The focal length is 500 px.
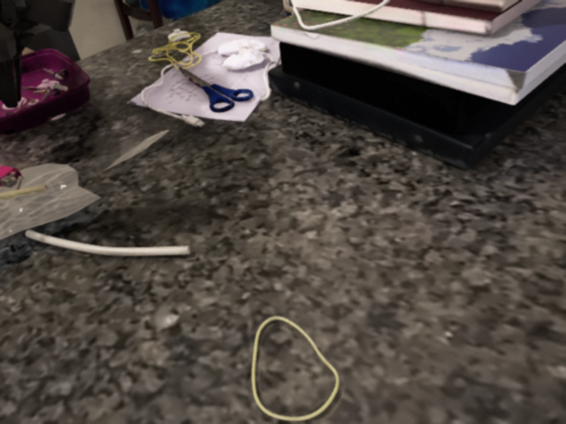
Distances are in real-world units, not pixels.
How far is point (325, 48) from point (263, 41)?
0.229 meters

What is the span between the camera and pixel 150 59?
0.690 m

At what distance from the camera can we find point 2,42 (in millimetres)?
456

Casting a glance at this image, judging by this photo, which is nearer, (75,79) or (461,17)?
(461,17)

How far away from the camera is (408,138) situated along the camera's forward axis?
46.5 centimetres

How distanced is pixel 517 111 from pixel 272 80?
26.1cm

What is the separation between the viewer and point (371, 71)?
1.529ft

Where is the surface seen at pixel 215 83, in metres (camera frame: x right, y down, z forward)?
(-0.084, -0.160, 0.618)

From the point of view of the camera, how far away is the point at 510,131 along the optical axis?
0.464m

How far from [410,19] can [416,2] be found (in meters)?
0.021

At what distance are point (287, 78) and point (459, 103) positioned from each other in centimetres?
20.4

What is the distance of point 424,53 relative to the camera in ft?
1.360

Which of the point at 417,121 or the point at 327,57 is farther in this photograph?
the point at 327,57

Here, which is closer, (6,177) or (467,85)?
(467,85)

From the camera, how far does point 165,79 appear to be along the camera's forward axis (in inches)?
25.29

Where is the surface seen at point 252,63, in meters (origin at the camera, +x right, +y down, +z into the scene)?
(-0.039, -0.188, 0.628)

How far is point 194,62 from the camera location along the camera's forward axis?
672mm
